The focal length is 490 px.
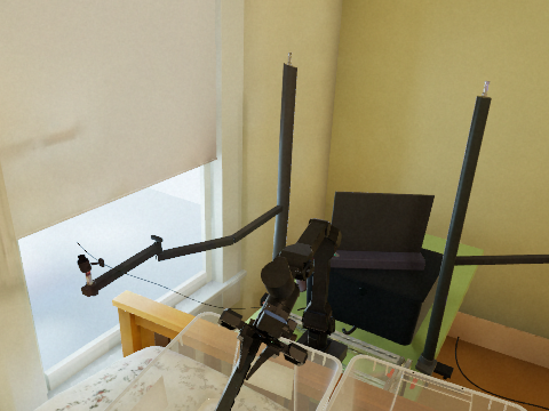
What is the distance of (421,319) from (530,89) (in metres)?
1.239

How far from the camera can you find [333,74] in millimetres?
2558

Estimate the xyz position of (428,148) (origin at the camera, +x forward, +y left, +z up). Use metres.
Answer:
(2.494, -0.790, 0.291)

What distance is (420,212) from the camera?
63.26 inches

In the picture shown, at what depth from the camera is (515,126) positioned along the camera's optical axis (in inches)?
88.98

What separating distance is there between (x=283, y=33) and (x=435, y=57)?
776 millimetres

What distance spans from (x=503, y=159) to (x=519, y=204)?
24.5 cm

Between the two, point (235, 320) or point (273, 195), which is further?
point (273, 195)

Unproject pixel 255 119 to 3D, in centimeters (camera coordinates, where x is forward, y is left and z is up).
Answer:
(205.6, 7.8, 36.1)

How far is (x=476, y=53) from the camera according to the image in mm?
2231

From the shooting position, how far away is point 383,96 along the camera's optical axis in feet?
8.230

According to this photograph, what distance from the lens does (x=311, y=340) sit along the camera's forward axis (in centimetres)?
140.4

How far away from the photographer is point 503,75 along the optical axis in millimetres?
2209

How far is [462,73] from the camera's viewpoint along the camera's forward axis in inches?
90.14

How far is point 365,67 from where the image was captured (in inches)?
98.49

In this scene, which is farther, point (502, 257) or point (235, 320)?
point (502, 257)

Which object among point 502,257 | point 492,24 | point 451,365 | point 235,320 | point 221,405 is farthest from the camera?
point 451,365

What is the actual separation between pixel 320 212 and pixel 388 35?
1042 millimetres

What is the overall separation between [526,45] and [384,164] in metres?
0.874

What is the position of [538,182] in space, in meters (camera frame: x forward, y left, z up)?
(2.298, -1.257, 0.112)

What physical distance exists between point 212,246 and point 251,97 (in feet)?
2.667

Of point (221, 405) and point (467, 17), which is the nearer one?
point (221, 405)

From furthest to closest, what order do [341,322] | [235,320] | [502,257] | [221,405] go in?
1. [341,322]
2. [502,257]
3. [235,320]
4. [221,405]
